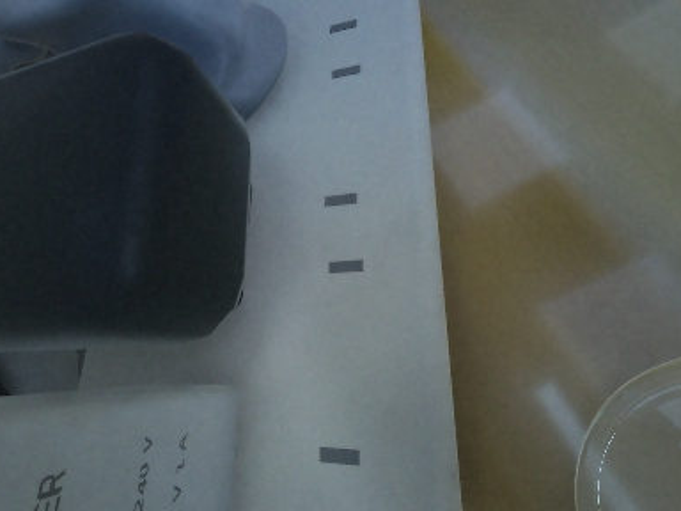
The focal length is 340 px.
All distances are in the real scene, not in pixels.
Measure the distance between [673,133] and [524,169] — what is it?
3.1 centimetres

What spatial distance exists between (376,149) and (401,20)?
0.03 meters

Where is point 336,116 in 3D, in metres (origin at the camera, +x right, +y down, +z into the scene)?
(-0.001, -0.028, 0.069)

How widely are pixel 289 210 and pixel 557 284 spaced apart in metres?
0.06

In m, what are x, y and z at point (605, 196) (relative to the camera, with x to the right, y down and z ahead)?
(0.059, -0.013, 0.079)

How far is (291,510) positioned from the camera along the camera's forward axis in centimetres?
5.0

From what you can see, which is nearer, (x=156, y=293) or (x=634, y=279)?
(x=156, y=293)

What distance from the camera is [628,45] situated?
88mm

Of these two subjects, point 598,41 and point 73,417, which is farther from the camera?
point 598,41

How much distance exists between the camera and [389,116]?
65mm

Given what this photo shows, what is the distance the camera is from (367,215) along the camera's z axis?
0.199ft

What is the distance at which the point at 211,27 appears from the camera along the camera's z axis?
0.06m

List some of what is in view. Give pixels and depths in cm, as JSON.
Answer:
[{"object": "black power adapter", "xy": [119, 238], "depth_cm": 3.3}]

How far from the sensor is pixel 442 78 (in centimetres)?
9.9

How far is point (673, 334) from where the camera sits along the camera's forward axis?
0.07 metres

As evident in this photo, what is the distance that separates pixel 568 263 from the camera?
0.08m

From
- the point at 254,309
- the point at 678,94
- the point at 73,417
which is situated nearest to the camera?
the point at 73,417

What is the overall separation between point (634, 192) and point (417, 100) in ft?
0.18
